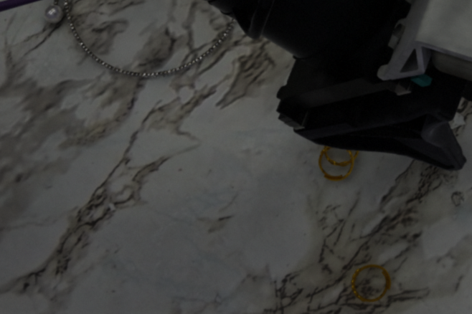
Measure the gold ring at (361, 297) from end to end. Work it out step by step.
Physical span: about 2.0 cm
Edges: (350, 283), (390, 283)
Apparent span = 390 - 350 = 40 px
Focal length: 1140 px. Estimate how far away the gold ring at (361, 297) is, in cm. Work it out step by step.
Depth = focal length * physical span / apparent span = 1140 * 2.0 / 40 = 57.0 cm
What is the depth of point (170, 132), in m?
0.623
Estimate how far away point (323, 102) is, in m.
0.471
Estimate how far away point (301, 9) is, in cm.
43.3
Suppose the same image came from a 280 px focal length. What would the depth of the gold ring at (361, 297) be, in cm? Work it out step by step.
Depth = focal length * physical span / apparent span = 280 * 2.0 / 40 = 14.0 cm
